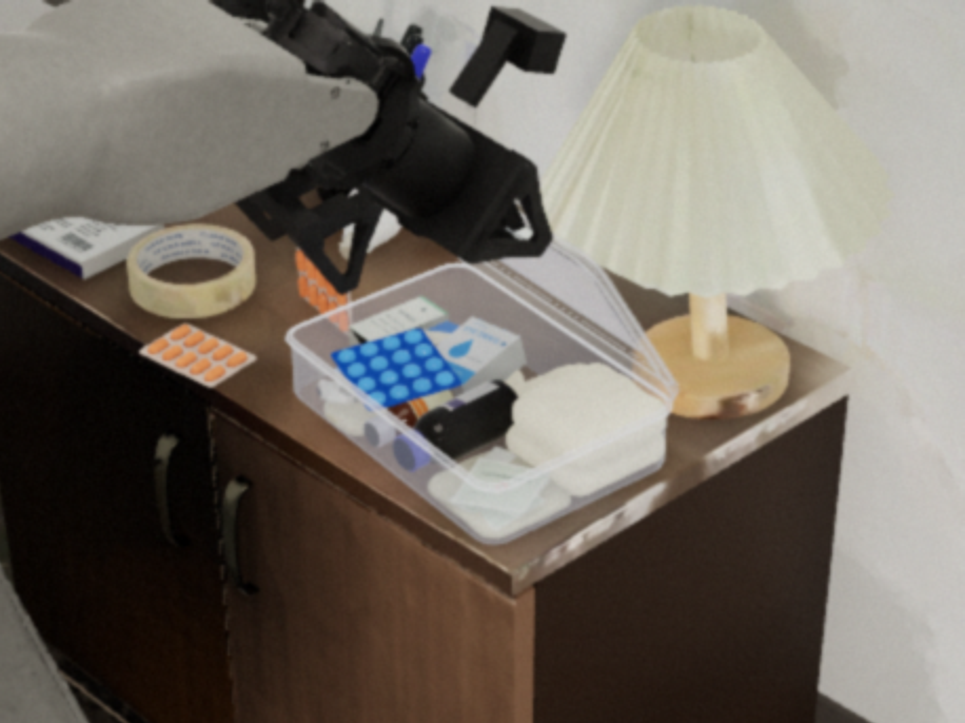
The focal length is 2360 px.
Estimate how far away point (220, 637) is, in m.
1.765
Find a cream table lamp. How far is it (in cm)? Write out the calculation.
Pixel: (681, 106)
Opposite edges: (571, 128), (813, 278)
Apparent size = sqrt((813 - 571)**2 + (278 - 128)**2) = 285 px
Real size ~ 18.2 cm
Distance from the camera = focal length * real size / apparent size = 2360 * 18.2 / 285 = 150.7 cm
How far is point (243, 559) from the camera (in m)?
1.688
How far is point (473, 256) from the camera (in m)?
1.335
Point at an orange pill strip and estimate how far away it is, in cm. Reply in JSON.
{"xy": [186, 344], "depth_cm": 165.5}
